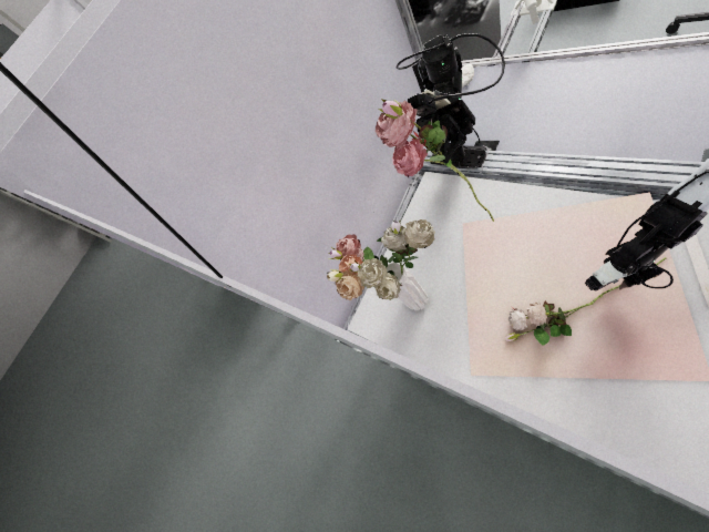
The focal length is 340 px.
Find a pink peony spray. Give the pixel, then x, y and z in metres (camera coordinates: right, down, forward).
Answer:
[389,121], at (0.057, -0.234, 0.548)

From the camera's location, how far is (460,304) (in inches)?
42.91

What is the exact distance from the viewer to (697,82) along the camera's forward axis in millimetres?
1040

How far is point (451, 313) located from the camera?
1091mm

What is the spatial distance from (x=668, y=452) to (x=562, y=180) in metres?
0.786

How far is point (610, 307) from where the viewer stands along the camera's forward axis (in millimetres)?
902

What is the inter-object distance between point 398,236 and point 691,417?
765 mm

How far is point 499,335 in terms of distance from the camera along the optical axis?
0.998 m

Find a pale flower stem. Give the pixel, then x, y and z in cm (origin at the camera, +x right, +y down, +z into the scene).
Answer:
[520, 323], at (46.0, 15.9, 94.0)

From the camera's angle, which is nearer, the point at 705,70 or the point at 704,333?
the point at 704,333

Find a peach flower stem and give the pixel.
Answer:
(348, 285)

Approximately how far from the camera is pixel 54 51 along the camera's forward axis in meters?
1.070

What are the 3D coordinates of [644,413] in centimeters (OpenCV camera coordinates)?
(67.6, 34.5, 79.0)

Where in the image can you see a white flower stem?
[415,237]

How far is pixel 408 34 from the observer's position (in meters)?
1.190

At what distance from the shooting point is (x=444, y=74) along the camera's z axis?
641mm

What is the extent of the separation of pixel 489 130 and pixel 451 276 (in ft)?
2.044

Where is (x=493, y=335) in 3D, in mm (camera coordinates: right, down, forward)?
(413, 206, 1005)

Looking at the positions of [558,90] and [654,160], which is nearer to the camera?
[654,160]

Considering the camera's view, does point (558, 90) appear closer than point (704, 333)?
No
